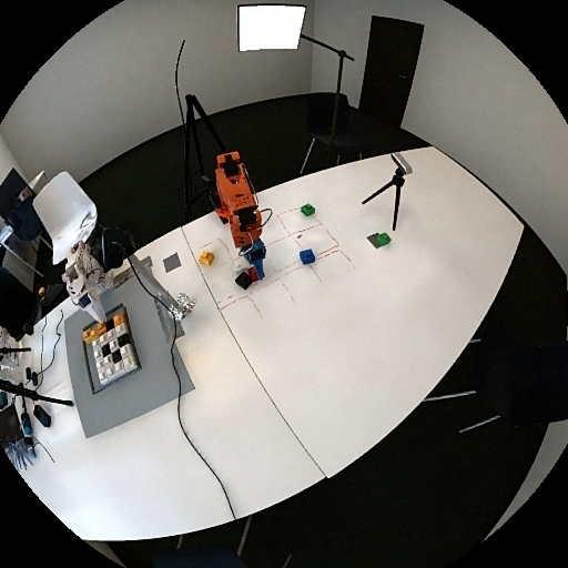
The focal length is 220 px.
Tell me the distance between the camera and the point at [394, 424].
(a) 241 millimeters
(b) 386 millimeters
b

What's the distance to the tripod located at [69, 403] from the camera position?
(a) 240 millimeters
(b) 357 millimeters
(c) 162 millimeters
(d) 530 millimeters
b

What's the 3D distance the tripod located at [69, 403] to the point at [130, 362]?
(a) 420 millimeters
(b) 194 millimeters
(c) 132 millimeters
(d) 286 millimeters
d

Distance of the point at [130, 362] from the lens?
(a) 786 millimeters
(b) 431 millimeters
b

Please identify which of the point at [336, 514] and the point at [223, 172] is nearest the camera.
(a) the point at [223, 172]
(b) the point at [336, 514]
a

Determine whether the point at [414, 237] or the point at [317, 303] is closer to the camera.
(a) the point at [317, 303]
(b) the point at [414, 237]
a

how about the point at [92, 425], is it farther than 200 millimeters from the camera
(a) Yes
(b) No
a

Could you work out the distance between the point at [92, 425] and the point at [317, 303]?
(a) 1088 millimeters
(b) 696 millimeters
b

